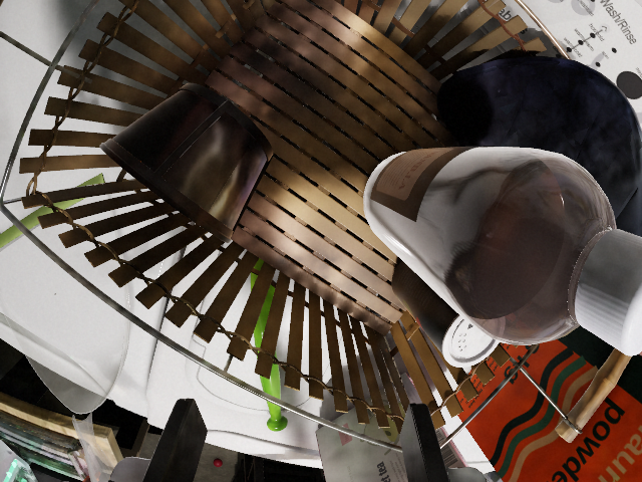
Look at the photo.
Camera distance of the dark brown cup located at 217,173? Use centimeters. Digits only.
13.7
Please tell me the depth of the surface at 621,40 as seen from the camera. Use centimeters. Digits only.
12.2
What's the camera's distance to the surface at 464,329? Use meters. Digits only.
0.156
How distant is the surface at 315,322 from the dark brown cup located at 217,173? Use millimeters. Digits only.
122
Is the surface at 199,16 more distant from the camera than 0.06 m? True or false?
True.
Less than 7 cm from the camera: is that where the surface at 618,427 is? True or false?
False.
